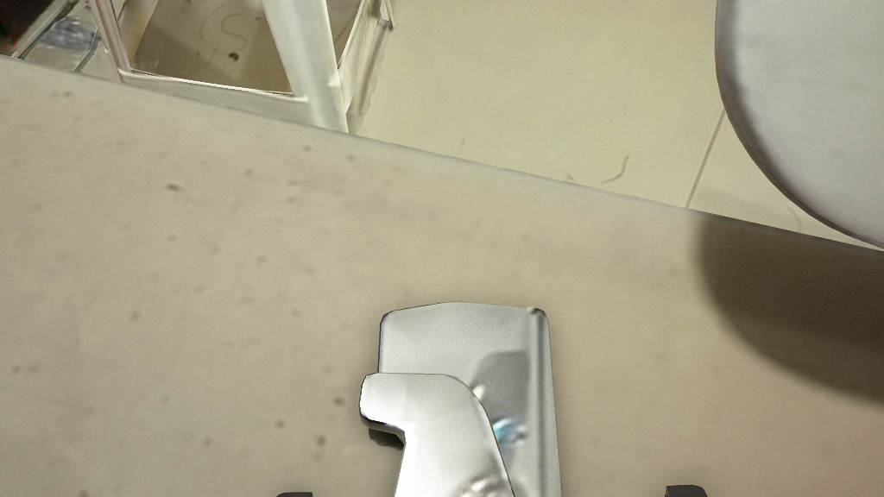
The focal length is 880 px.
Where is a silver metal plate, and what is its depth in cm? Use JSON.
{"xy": [458, 411], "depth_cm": 19.1}
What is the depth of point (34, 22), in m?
1.369
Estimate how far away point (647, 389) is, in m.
0.207
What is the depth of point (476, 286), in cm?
22.0
